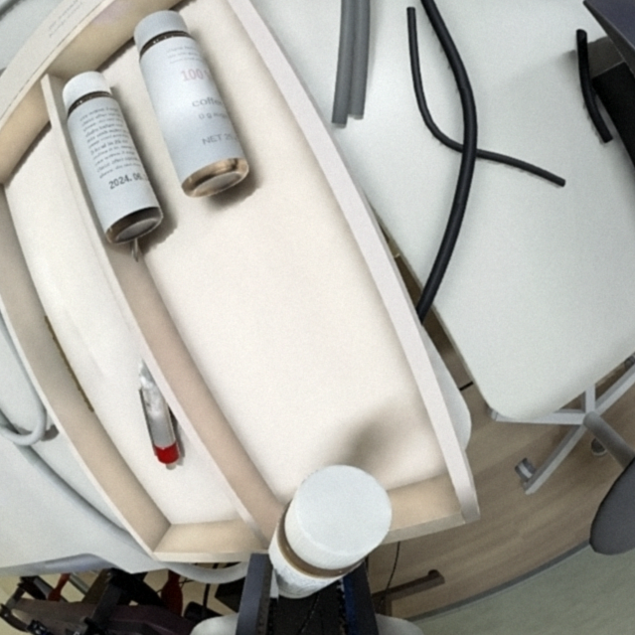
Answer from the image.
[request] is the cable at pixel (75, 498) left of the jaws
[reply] yes
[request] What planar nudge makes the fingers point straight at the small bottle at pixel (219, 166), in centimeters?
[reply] left: 2.7, up: 12.7
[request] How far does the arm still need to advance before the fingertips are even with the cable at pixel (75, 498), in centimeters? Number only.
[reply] 10.7
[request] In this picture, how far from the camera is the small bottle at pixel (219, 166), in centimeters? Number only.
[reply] 9.9
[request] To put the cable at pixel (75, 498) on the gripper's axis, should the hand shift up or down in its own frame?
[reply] down
